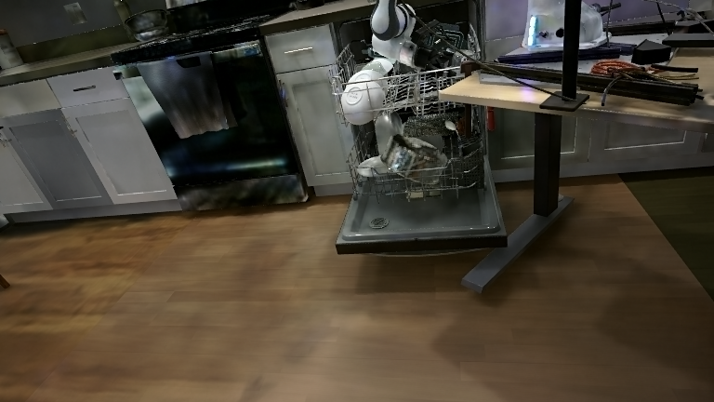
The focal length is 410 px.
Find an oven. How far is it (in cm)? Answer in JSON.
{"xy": [220, 87], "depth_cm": 186.6}
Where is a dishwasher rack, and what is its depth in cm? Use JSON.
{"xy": [432, 188], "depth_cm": 162.2}
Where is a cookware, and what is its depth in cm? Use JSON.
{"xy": [151, 23], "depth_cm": 228.0}
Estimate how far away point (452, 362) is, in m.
1.22
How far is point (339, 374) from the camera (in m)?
1.26
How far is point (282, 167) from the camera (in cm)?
209.1
